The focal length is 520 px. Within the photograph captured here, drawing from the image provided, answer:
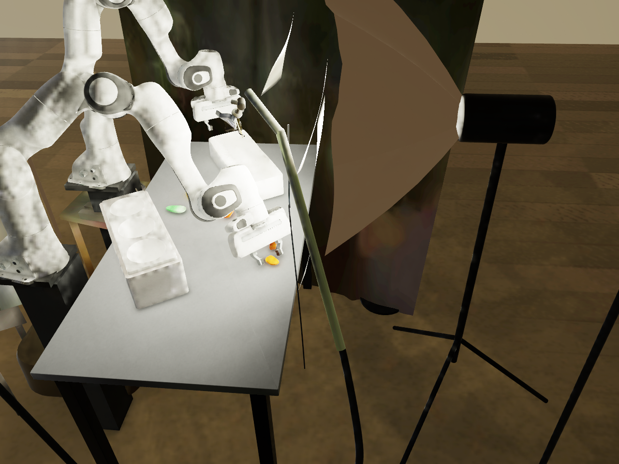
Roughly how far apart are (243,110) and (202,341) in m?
1.07

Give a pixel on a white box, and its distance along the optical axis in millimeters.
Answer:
(155, 275), 1374 millimeters

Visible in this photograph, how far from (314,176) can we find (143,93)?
0.76 metres

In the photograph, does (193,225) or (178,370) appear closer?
(178,370)

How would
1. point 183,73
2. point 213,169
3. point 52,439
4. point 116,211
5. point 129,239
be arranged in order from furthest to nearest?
point 213,169 → point 183,73 → point 116,211 → point 129,239 → point 52,439

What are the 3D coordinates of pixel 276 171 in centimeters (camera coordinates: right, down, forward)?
(-11.3, -20.9, 181.7)

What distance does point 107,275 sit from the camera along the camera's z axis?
5.012 feet

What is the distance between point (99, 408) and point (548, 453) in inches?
57.87

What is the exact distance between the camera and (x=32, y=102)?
1312 mm

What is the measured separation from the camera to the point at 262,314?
138.9 cm

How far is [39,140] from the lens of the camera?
1.33 m

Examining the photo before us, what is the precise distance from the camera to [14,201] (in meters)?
1.33

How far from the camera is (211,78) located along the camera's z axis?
6.306 feet

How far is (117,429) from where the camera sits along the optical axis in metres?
1.95

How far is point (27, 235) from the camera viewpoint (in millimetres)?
1428

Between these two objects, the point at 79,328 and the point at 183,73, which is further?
the point at 183,73

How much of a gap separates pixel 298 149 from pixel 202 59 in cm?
49.9

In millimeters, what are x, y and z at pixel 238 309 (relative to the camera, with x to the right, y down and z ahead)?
(-191, 208, 1407)
